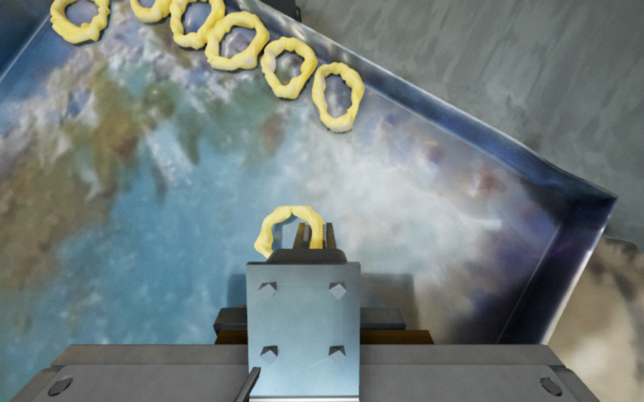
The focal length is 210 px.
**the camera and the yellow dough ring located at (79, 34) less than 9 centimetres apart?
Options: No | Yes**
No

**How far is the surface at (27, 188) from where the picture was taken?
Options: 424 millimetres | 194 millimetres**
194 millimetres

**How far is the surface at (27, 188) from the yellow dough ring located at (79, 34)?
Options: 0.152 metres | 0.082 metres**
0.152 metres

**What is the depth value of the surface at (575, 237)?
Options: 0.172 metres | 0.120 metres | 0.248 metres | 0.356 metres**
0.172 metres

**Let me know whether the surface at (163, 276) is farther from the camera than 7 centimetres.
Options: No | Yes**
Yes

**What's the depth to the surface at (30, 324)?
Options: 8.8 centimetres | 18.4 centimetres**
18.4 centimetres

